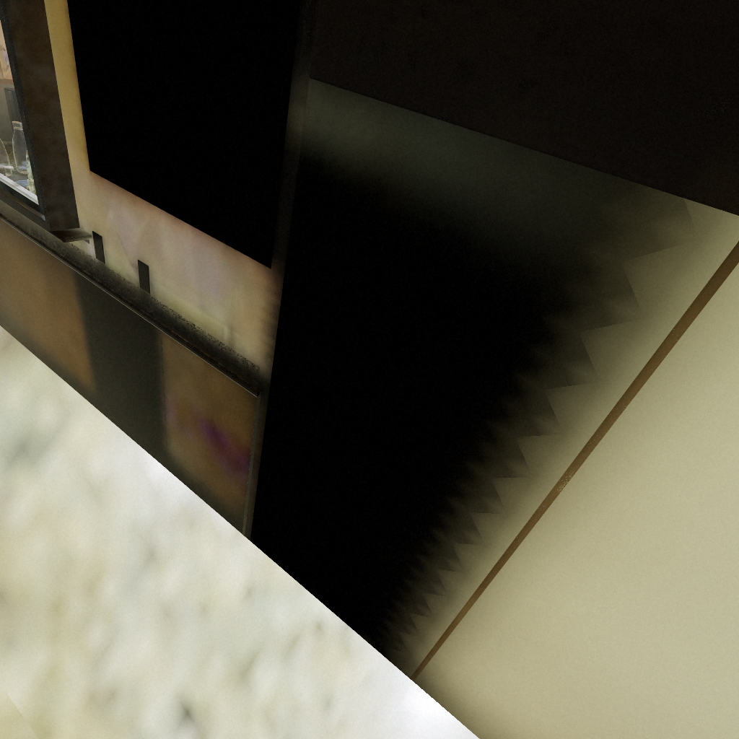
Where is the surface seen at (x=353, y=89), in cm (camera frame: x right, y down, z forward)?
(-3.5, -60.9, 91.6)

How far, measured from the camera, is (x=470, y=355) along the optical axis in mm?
1007

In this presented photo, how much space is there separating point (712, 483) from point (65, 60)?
2177 mm

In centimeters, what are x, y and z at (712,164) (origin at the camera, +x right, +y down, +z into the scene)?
(53.3, -31.9, 65.5)

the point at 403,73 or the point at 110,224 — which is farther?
the point at 110,224

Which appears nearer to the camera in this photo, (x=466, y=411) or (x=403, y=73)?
(x=403, y=73)

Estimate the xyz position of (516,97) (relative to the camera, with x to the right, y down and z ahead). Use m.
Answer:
(0.265, -0.490, 0.761)

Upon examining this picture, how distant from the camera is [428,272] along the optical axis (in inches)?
38.77

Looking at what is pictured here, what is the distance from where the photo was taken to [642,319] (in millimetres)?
786

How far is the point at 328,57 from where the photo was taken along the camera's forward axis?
3.017 ft

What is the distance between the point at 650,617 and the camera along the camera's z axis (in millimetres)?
1013

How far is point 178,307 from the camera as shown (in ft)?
5.234

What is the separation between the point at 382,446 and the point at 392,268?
0.544 meters

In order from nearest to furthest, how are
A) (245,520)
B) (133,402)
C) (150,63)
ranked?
(150,63) < (245,520) < (133,402)

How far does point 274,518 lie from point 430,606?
0.733m

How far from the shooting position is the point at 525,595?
120.1 centimetres

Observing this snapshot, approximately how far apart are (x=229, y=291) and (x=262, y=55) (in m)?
0.664

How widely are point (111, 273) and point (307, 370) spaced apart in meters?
1.062

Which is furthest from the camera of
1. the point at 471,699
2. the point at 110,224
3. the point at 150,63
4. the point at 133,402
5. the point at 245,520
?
the point at 133,402

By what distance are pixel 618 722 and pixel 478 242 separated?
4.552 ft

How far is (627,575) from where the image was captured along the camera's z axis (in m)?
1.004

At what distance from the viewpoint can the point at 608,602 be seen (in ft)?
3.486

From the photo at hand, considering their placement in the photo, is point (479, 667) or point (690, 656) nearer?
point (690, 656)
